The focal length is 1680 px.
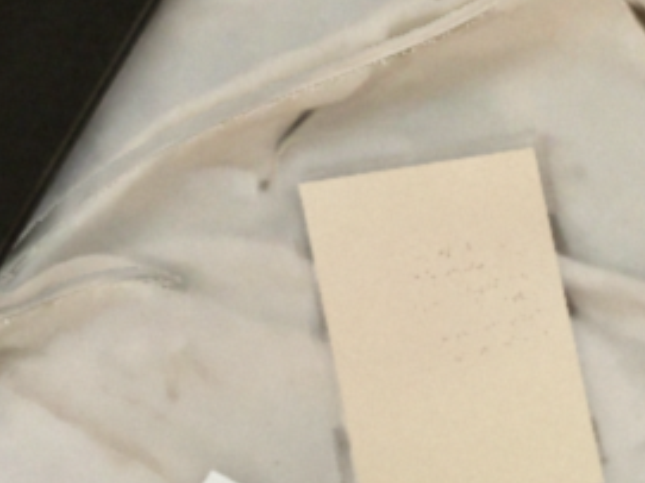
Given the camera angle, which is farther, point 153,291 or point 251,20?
point 251,20

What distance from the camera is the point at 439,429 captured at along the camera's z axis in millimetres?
1010

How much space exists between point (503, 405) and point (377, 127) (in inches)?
8.02

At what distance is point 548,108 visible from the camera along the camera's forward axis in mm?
1088

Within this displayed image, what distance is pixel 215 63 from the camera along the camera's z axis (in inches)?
43.73

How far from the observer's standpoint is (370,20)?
3.666 feet

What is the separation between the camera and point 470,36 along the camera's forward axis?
1094mm

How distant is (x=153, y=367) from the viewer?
103.6cm

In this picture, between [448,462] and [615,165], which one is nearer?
[448,462]

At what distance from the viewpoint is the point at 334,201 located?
1.062 meters

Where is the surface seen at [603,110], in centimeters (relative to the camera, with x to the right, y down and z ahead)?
(18.3, -8.5, 108.6)

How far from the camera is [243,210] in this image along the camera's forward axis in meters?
1.071

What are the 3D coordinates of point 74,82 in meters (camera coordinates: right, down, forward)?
(-0.156, -0.100, 1.071)

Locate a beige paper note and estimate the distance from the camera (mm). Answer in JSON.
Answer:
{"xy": [436, 315], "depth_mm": 1033}

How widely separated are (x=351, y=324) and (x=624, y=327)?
17.0cm

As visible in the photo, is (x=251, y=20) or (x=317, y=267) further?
(x=251, y=20)

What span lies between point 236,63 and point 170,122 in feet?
0.197

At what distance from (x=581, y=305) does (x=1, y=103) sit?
15.17 inches
